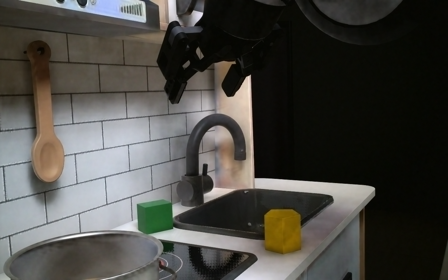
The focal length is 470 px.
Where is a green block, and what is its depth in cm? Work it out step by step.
Location: (153, 217)
Edge pixels: (137, 217), (172, 215)
Span in the image = √((172 - 137)² + (217 - 215)²) = 35 px
Physical span ≈ 4.6 cm
Distance from the camera = focal length · physical span / span in the image = 470 · 4.6 / 35 = 61.8 cm
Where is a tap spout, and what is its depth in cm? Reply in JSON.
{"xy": [234, 130], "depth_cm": 79.8}
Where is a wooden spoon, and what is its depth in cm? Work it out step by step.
Location: (46, 162)
Edge pixels: (40, 40), (49, 182)
Span in the image = √((49 - 40)² + (182 - 40)²) = 142 px
Physical span ≈ 15.0 cm
Distance from the camera = focal length · physical span / span in the image = 470 · 15.0 / 142 = 49.6 cm
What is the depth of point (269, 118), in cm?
217.1
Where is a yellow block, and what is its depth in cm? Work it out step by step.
Location: (279, 231)
Edge pixels: (282, 209), (283, 254)
Span in the image = √((283 - 282)² + (254 - 209)²) = 45 px
Physical span ≈ 5.3 cm
Distance from the camera = focal length · physical span / span in the image = 470 · 5.3 / 45 = 55.4 cm
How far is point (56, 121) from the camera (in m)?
0.551
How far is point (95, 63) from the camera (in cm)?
60.3
